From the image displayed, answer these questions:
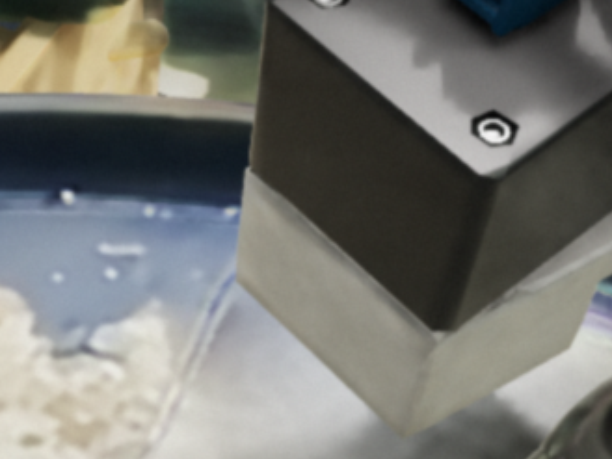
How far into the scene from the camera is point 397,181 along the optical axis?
146mm

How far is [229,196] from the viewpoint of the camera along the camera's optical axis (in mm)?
337

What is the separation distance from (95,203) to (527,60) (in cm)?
20.3

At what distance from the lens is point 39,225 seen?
334 mm

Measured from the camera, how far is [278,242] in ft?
0.554

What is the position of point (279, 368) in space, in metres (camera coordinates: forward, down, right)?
(0.316, 0.028, -0.005)

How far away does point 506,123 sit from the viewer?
142 mm

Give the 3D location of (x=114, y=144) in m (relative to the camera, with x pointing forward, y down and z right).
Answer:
(0.331, -0.018, -0.040)

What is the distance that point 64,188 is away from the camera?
336 millimetres

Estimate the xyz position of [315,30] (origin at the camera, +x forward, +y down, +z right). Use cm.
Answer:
(14.6, -1.8, 0.1)

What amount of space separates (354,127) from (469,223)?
0.014m

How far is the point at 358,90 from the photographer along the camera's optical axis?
5.65 inches

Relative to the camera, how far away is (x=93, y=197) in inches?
13.30

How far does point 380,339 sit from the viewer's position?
16.3 centimetres
